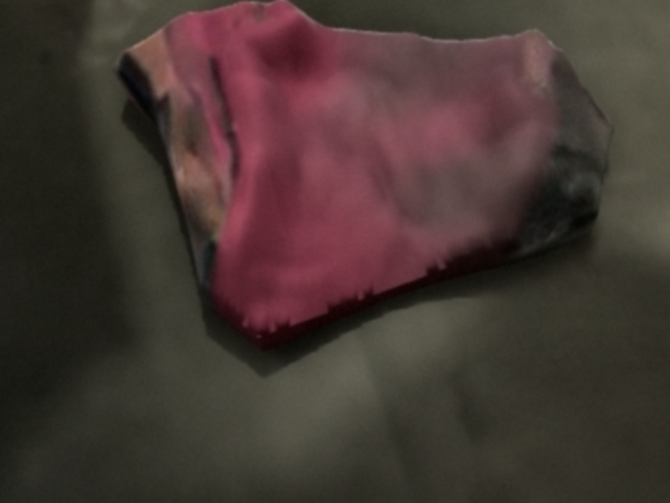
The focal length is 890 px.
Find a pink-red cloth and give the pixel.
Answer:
(398, 178)

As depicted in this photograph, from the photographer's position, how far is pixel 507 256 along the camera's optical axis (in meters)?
0.397

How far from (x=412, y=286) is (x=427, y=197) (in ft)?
0.128

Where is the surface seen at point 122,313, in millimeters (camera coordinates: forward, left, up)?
(400, 96, -28)

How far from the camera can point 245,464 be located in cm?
37.6

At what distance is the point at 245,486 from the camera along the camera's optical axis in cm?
37.3

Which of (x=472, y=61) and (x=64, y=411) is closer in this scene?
(x=64, y=411)

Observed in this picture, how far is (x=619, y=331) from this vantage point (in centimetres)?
39.8

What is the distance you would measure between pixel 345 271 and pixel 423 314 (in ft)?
0.136

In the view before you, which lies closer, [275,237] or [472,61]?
[275,237]

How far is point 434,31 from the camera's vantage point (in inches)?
17.93

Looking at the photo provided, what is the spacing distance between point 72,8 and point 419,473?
294mm

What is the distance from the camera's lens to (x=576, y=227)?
398mm

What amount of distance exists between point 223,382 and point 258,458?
1.40 inches

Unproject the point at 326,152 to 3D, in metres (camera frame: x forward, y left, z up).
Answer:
(0.402, 0.004, 0.044)

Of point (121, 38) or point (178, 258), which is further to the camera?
point (121, 38)

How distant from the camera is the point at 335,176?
0.396m

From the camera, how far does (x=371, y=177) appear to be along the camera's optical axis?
0.399 meters
